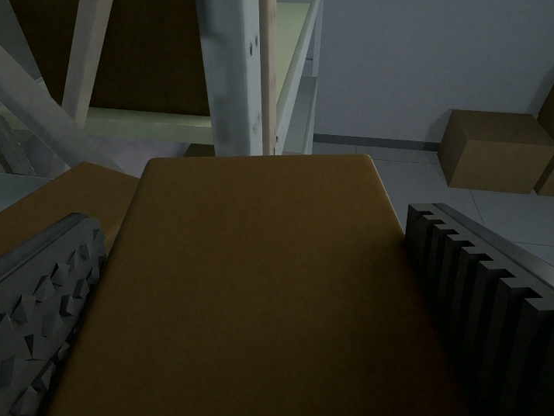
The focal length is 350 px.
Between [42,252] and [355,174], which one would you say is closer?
[42,252]

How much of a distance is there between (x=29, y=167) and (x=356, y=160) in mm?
575

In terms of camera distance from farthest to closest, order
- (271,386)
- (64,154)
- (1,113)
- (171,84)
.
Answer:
(1,113)
(171,84)
(64,154)
(271,386)

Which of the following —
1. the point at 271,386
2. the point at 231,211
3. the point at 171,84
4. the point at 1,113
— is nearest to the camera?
the point at 271,386

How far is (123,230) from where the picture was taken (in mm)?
68

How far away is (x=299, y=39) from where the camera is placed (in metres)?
0.702

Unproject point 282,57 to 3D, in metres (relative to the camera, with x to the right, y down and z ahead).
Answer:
(0.010, -0.268, 0.624)

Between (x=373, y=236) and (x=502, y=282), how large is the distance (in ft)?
0.093

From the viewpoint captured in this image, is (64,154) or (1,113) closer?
(64,154)

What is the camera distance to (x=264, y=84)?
0.328 meters

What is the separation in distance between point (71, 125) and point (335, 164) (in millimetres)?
316

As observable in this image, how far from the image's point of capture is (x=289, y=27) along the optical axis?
0.765m

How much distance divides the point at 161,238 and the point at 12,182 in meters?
0.368

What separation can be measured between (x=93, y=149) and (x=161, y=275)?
32.0cm

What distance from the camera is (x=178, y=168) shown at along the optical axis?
0.274ft

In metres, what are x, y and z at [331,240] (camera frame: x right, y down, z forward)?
(0.010, 0.006, 0.066)

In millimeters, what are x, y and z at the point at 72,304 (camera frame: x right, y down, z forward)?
(-31, 15, 53)

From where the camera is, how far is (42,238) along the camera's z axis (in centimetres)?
5.3

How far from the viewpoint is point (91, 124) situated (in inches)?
18.05

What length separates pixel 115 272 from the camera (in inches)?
2.38

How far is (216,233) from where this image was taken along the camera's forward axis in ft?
0.222

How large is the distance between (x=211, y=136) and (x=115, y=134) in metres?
0.133

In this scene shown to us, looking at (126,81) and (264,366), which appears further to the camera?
(126,81)
